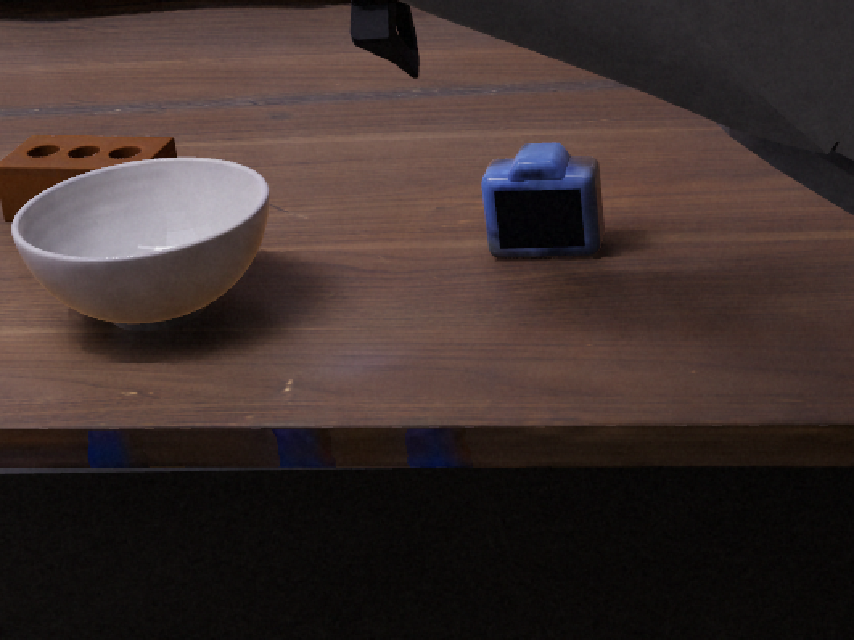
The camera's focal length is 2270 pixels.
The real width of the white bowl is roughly 0.13 m.
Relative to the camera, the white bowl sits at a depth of 1.32 m.
